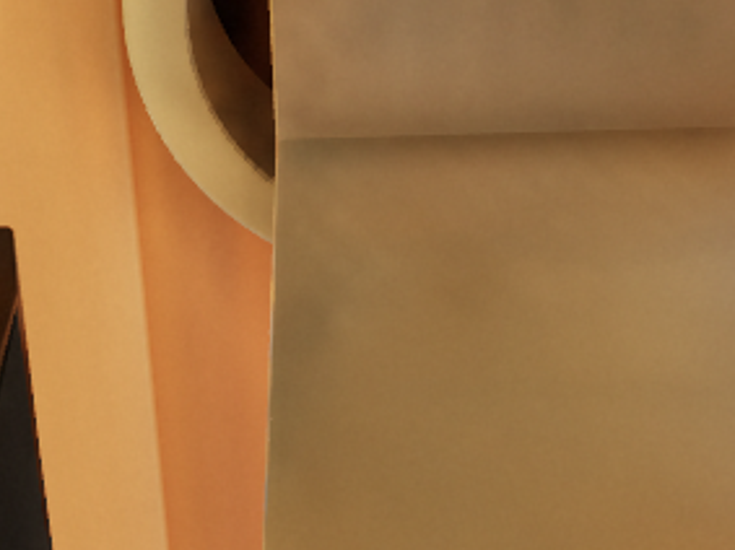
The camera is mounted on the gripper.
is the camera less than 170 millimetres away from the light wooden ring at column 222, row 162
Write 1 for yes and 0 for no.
1
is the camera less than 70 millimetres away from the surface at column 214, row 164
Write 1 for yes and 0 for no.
0
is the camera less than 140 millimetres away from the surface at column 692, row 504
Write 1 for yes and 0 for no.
1
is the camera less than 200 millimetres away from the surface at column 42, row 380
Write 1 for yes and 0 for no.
1
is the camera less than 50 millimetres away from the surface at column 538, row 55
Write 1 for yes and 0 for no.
0
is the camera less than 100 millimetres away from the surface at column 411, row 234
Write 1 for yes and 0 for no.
1
